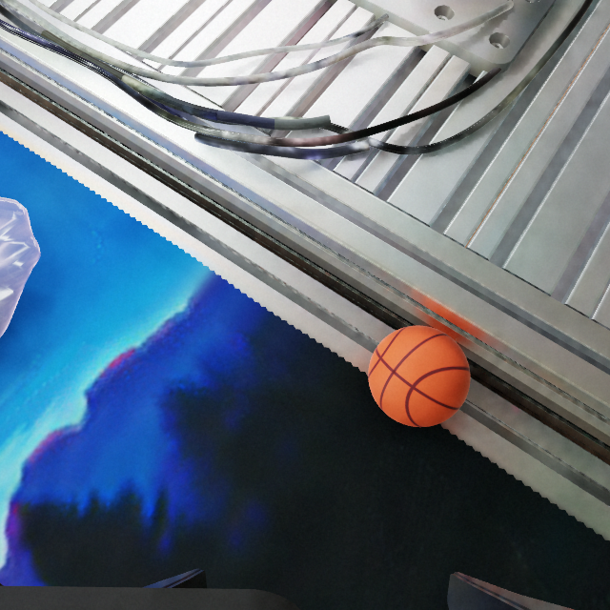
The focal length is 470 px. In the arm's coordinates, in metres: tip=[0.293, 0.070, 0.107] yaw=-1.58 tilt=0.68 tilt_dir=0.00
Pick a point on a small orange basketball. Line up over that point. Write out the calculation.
Small orange basketball: at (426, 387)
Where the gripper would land: (328, 524)
Error right in the image ≈ 0.054 m
Error up in the image ≈ 0.078 m
Image right, in the arm's axes = (cos(yaw), sin(yaw)) = (cos(-1.58), sin(-1.58)) = (-0.009, -1.000)
Image up, in the arm's axes = (-sin(yaw), cos(yaw)) = (1.000, -0.009)
Move = error right × image right + error up × image up = 0.054 × (-0.009, -1.000) + 0.078 × (1.000, -0.009) = (0.078, -0.055) m
Goal = tip + move = (0.293, 0.070) + (0.078, -0.055) = (0.371, 0.015) m
Distance to move = √(0.078² + (-0.055)²) = 0.095 m
Lined up before moving (within 0.02 m)? 0.095 ≥ 0.02, so no
